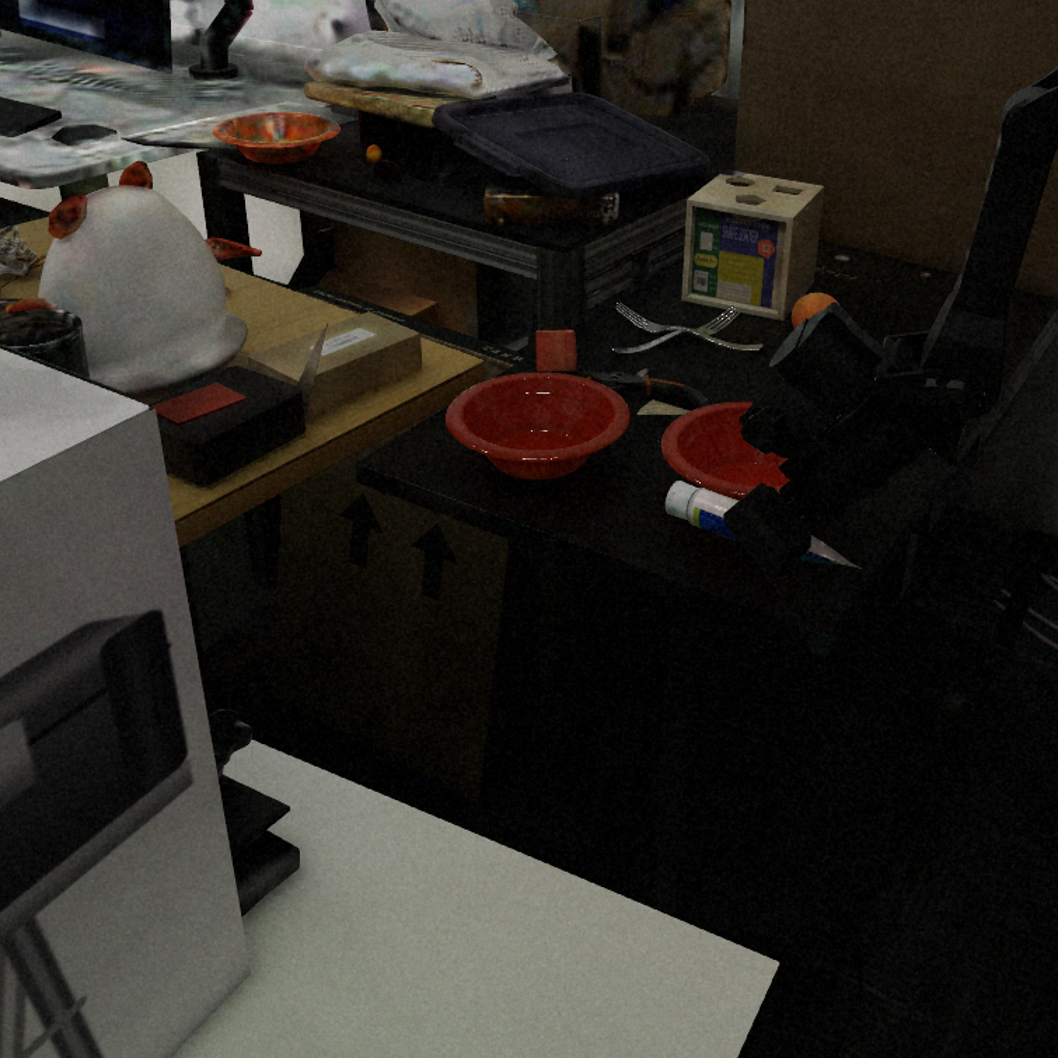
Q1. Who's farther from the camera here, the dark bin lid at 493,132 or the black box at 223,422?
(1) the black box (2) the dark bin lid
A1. (2)

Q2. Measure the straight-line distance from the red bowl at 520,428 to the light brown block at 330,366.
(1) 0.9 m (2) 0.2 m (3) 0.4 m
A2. (2)

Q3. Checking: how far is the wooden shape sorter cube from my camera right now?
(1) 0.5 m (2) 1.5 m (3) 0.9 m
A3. (2)

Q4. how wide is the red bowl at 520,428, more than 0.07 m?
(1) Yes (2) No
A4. (1)

